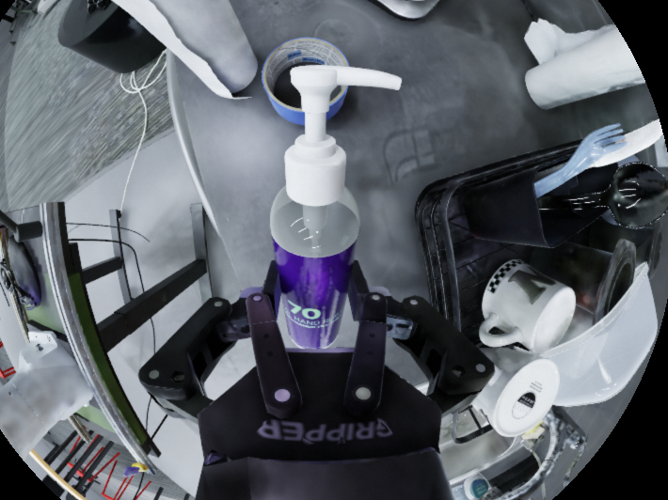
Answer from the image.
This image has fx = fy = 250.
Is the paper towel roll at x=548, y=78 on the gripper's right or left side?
Hmm, right.
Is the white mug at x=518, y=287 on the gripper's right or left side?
Hmm, right.
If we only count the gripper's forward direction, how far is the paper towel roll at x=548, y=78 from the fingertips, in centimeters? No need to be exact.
The paper towel roll at x=548, y=78 is 11 cm ahead.
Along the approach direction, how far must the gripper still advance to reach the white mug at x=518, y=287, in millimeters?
I'd say 7 mm.
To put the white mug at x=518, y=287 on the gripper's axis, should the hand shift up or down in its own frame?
Move down.
